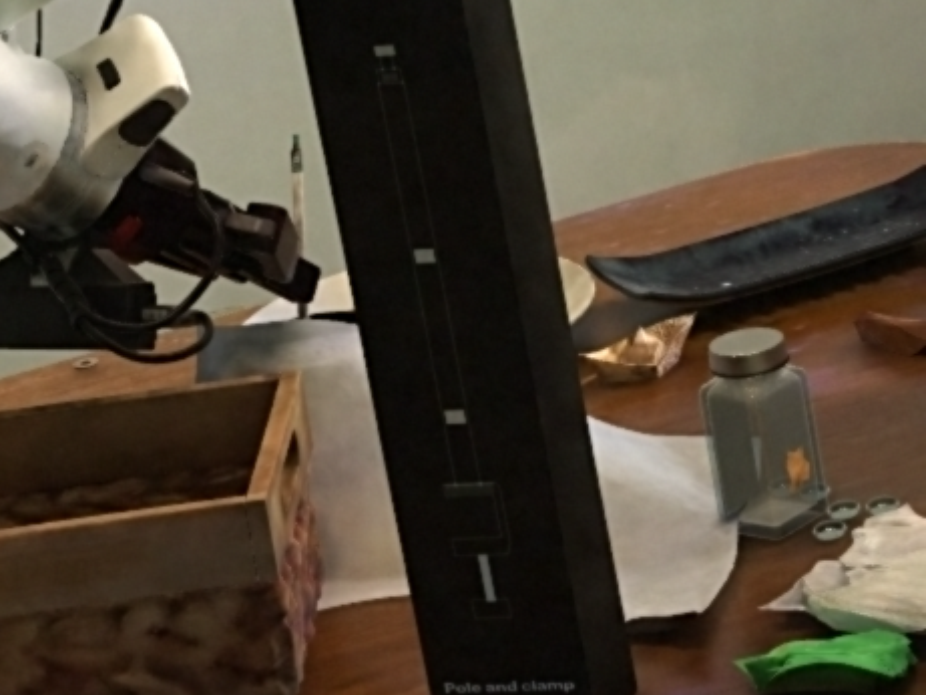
What gripper opening do I need for the glass jar at x=750, y=432?
0.06 meters
The glass jar at x=750, y=432: how long?
0.09 meters
the depth at the glass jar at x=750, y=432?
3.05 meters
From the camera, how far is the black curved tray?
3.47 meters
